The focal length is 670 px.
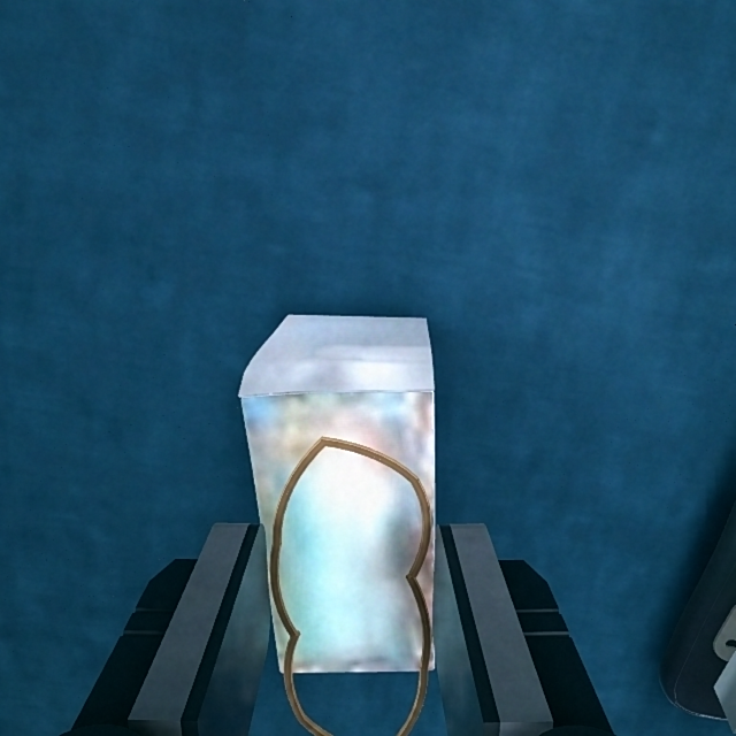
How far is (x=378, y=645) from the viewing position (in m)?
0.120

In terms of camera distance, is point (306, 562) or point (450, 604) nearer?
point (450, 604)

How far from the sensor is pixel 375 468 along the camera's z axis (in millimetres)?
107

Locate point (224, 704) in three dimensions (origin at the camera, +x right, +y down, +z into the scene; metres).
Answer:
(-0.016, 0.037, 0.074)

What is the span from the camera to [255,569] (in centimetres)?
9.2

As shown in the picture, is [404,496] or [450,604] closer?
[450,604]

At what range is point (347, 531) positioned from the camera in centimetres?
11.1

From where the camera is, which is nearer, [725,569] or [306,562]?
[306,562]

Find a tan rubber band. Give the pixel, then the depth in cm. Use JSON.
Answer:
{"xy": [415, 713], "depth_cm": 10.8}

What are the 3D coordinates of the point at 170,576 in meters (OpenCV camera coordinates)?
(-0.027, 0.028, 0.090)

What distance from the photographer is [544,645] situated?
3.06 inches

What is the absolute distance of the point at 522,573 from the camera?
0.091 metres

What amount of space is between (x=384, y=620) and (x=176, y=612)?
0.051m

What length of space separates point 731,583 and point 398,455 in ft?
0.314

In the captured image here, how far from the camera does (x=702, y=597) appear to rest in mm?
156

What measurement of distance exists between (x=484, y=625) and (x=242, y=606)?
3.0cm

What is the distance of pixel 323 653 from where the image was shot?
0.121 metres
